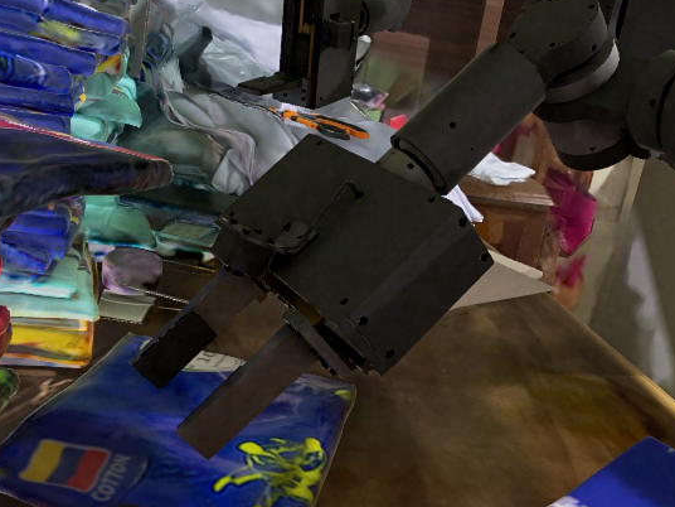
- closer one? the point at column 212, row 143 / the point at column 447, row 168
- the point at column 447, row 168
- closer one? the point at column 654, row 87 / the point at column 147, row 240
- the point at column 654, row 87
- closer one? the point at column 349, row 319 / the point at column 38, row 442
- the point at column 349, row 319
- Straight-line distance, the point at column 447, row 168 to the point at column 349, row 319?
- 11.8 centimeters
- camera to the point at column 227, row 157 distance pls
- 101.0 centimeters
- Could you tell me how far apart the point at column 38, row 442 and the point at column 227, row 157 really are?
- 56.3 centimeters
